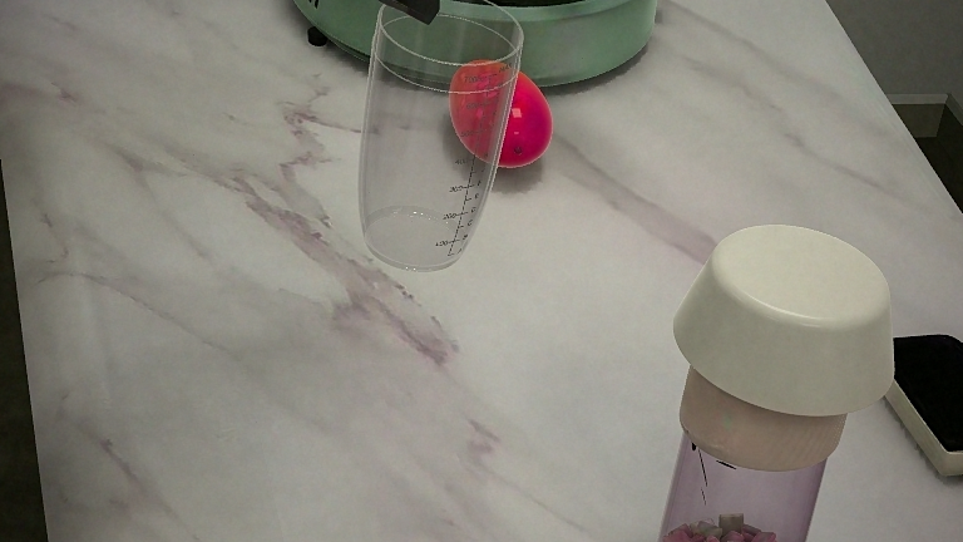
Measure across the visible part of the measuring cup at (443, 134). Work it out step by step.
Actual span ~ 8.3 cm
Edges: (362, 125), (502, 142)
Apparent span = sqrt((502 - 362)**2 + (142 - 125)**2) = 141 px
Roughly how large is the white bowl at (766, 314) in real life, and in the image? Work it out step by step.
Actual span ~ 11.3 cm
Edges: (673, 320), (891, 320)
Apparent span = 891 - 673 = 218 px
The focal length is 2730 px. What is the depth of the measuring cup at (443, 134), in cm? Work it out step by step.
Depth = focal length * actual span / apparent span = 2730 * 8.3 / 141 = 160.7 cm
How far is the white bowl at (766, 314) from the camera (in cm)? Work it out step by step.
Depth = focal length * actual span / apparent span = 2730 * 11.3 / 218 = 141.5 cm
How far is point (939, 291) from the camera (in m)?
1.80
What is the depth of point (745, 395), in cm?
138.7
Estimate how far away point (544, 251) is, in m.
1.78
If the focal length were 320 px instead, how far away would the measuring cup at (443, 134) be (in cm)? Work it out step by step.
Depth = focal length * actual span / apparent span = 320 * 8.3 / 141 = 18.8 cm
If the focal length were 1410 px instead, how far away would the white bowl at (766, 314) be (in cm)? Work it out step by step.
Depth = focal length * actual span / apparent span = 1410 * 11.3 / 218 = 73.1 cm
